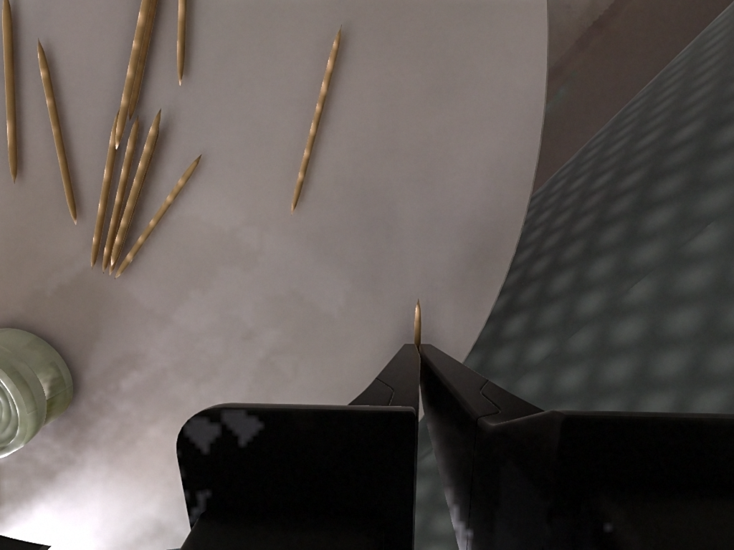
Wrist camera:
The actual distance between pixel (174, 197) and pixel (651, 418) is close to 0.14m.
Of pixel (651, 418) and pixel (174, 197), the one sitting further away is pixel (174, 197).
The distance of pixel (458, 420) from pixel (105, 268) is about 0.14m.
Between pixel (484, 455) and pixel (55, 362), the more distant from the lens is pixel (55, 362).
